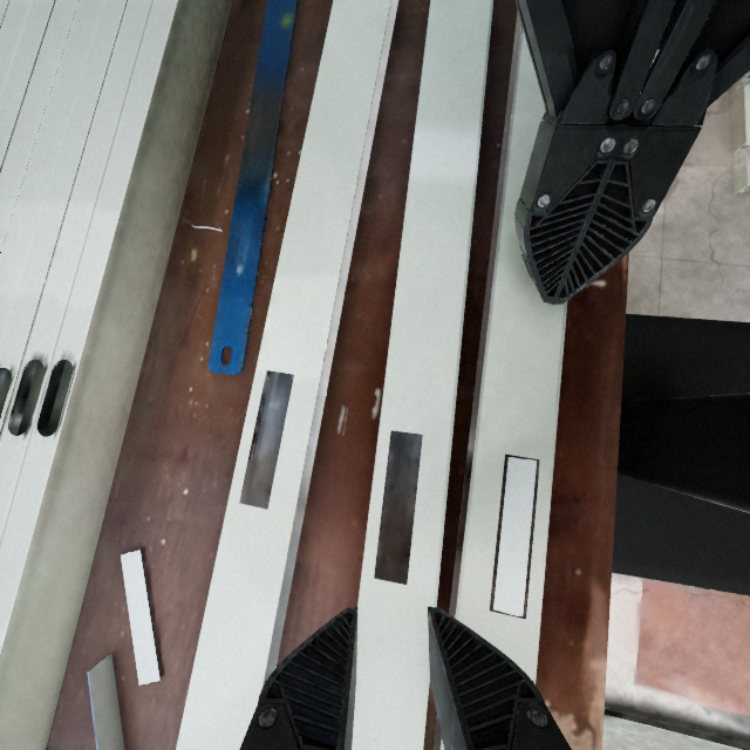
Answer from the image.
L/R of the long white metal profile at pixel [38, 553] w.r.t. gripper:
left
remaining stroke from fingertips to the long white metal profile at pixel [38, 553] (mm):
46
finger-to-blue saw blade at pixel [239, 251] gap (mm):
235
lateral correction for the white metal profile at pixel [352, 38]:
left
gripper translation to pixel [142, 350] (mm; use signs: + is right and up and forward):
-167, +131, +78
